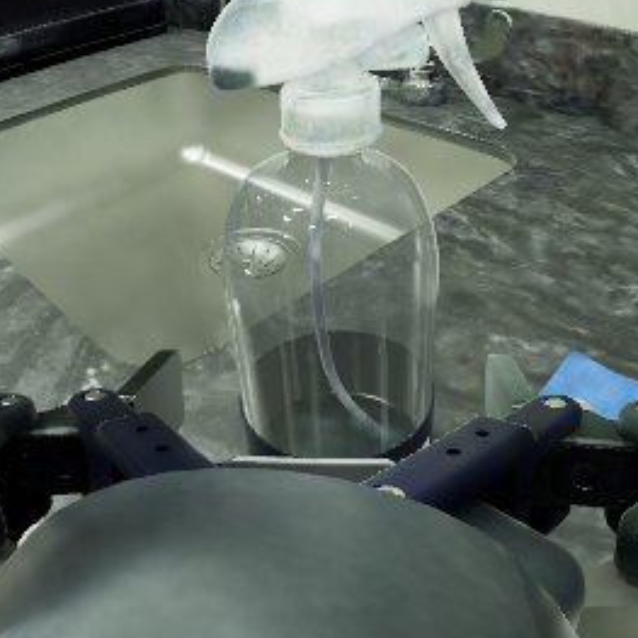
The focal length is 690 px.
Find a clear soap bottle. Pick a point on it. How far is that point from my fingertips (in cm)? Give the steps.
Where the fingertips would meet: pixel (334, 374), depth ≈ 19.7 cm
Clear soap bottle: pixel (348, 311), depth ≈ 20.3 cm
Forward = object depth − fingertip depth = 20.3 − 19.7 = 0.6 cm
Right of the fingertips ≈ 0.4 cm
Down from the fingertips ≈ -1.8 cm
Distance = √(forward² + right² + down²) = √(0.6² + 0.4² + (-1.8)²) = 1.9 cm
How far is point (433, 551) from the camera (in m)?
0.057
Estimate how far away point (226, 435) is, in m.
0.313
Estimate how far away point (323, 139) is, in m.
0.197
